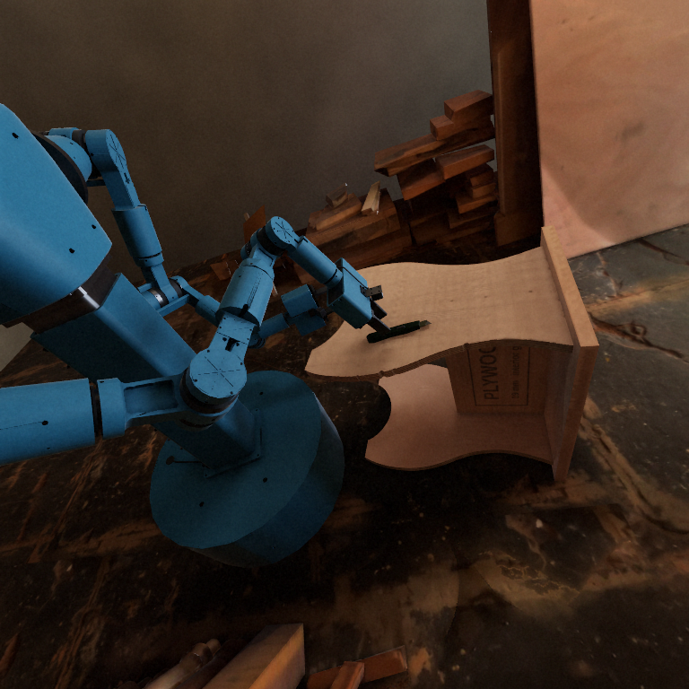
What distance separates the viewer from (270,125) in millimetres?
2100

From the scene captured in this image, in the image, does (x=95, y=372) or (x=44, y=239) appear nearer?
(x=44, y=239)

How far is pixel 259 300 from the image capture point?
0.51 meters

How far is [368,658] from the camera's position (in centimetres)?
77.2

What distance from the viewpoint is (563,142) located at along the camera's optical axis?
4.206 ft

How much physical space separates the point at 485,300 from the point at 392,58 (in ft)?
6.26

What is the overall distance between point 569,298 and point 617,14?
4.062ft

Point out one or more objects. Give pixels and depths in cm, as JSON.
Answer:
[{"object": "cream curved wooden stool", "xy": [487, 326], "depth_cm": 69.4}, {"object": "green utility knife", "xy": [394, 330], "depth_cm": 76.2}]

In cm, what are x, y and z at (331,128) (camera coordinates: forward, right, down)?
(211.6, -8.4, -139.6)

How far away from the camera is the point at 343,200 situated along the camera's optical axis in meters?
1.82

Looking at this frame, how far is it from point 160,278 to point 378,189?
1.33 metres

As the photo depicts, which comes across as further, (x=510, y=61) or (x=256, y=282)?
(x=510, y=61)

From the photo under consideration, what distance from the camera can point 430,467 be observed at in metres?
1.03

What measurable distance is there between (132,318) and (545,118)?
1.56 m

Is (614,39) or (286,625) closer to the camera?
(286,625)

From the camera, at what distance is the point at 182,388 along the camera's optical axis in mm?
435

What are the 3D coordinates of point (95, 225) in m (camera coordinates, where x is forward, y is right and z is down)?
(0.592, -0.451, -0.215)

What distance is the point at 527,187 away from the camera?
1.52 meters
